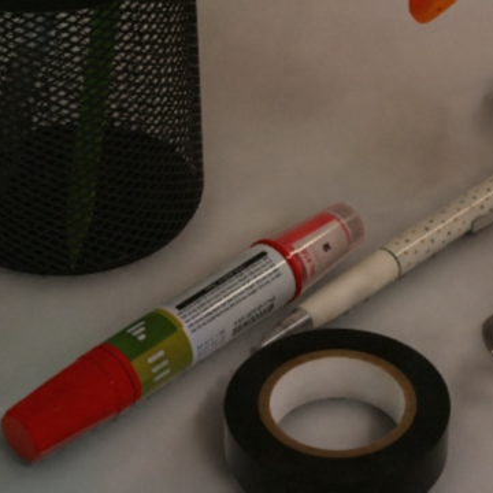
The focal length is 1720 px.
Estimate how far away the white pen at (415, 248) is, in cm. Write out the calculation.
Physical size ≈ 1.0 cm
Edge pixels: (405, 232), (423, 260)
Size in the image = √((423 − 405)² + (260 − 232)²) = 33 px
Depth = focal length × physical size / size in the image = 1720 × 1.0 / 33 = 52.1 cm
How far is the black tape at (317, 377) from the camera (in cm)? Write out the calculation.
Physical size ≈ 6.1 cm
Edge pixels: (223, 410), (450, 410)
Size in the image = 450 − 223 = 227 px
Depth = focal length × physical size / size in the image = 1720 × 6.1 / 227 = 46.2 cm
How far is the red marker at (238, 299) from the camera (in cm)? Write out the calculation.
Physical size ≈ 2.0 cm
Edge pixels: (218, 268), (254, 324)
Size in the image = √((254 − 218)² + (324 − 268)²) = 67 px
Depth = focal length × physical size / size in the image = 1720 × 2.0 / 67 = 51.3 cm
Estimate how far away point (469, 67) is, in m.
0.64
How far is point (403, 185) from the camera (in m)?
0.58
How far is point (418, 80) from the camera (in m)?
0.63
